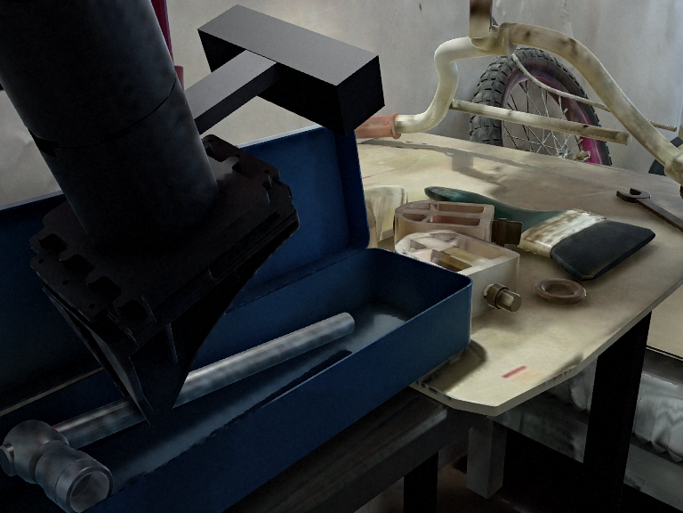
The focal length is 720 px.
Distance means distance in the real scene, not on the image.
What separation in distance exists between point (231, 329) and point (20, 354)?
117 millimetres

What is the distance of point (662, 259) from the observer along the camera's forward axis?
1.918 ft

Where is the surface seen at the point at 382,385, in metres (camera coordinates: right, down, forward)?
(0.023, 0.071, 0.399)

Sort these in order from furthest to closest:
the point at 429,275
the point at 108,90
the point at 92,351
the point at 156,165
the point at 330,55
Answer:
the point at 429,275
the point at 92,351
the point at 330,55
the point at 156,165
the point at 108,90

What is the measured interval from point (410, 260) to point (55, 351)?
228mm

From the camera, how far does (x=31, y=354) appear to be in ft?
1.180

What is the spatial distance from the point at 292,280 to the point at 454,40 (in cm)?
41.4

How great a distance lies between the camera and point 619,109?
70.4cm

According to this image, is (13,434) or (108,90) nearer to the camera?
(108,90)

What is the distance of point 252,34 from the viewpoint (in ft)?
1.054

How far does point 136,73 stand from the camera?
23.5 centimetres

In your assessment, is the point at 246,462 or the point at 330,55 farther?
the point at 246,462

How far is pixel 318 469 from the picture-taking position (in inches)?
14.45

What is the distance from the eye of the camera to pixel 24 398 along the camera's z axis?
340mm

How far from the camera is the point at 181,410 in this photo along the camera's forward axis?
403 millimetres

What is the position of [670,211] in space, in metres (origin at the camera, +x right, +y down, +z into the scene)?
(0.309, -0.042, 0.687)

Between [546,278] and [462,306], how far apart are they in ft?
0.468

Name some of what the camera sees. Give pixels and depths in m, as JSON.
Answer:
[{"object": "silver metal rod", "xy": [65, 472], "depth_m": 0.276}, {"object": "green paint brush", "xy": [596, 239], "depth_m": 0.585}, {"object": "brown ring", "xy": [566, 284], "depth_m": 0.535}]
